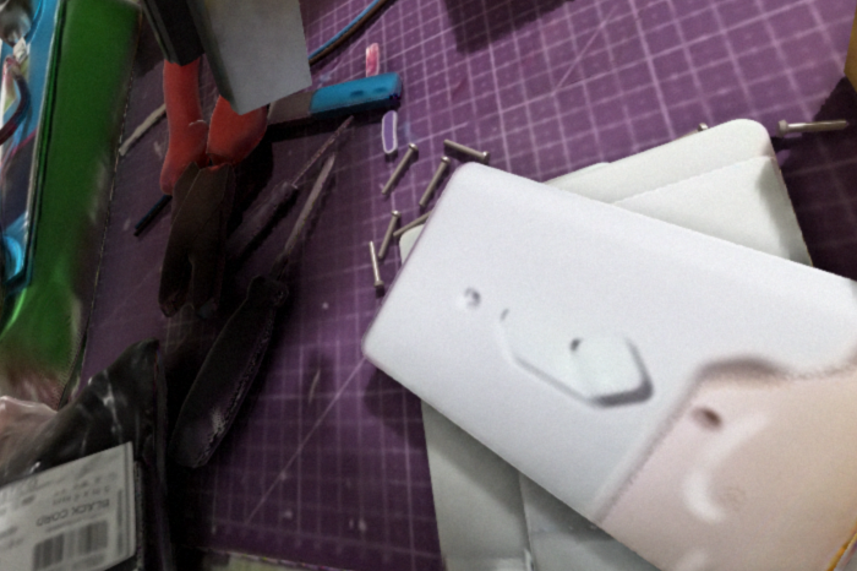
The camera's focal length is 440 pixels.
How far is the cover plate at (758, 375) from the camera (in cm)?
10.4
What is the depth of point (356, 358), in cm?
17.4
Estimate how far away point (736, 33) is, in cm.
13.2
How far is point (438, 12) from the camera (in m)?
0.20
